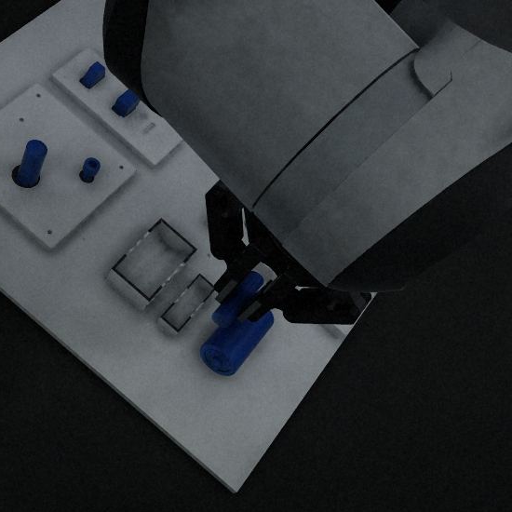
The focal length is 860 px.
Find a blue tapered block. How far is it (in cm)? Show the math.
Position in the image: (98, 73)
Edges: (84, 84), (102, 66)
Span in pixels = sqrt((102 - 84)^2 + (84 - 66)^2) = 25 px
Physical span ≈ 2.2 cm
Distance from the camera = focal length * physical span / span in pixels = 860 * 2.2 / 25 = 75.7 cm
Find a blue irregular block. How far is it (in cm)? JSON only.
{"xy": [122, 107], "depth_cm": 72.6}
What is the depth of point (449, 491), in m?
0.72
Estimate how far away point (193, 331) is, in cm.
68.3
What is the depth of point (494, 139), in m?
0.33
